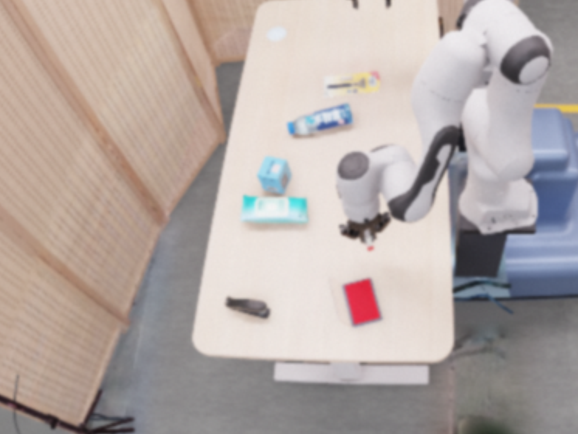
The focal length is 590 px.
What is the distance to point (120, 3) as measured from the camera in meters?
1.933

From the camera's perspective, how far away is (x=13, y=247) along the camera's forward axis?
1.756 m

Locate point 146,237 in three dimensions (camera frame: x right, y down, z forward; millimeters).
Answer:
(-623, 96, 2544)

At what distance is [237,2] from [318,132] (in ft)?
3.963

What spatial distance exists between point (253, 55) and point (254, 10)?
79.4 cm

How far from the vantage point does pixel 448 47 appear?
100.8 cm

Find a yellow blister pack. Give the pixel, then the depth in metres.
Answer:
[332,82], 1.944 metres

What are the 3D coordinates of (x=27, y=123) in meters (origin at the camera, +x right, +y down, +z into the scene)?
(-0.828, -0.279, 1.729)

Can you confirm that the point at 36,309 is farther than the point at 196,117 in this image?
No

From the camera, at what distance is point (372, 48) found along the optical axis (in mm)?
1990

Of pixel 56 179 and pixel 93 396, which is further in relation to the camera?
pixel 93 396

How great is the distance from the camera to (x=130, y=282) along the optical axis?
2465 mm

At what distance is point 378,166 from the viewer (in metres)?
1.235

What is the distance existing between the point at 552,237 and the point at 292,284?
0.932m

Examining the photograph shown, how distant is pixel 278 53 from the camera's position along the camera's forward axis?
2.067 m

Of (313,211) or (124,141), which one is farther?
(124,141)

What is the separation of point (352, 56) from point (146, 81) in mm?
811

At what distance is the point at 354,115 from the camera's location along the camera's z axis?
1.861 meters
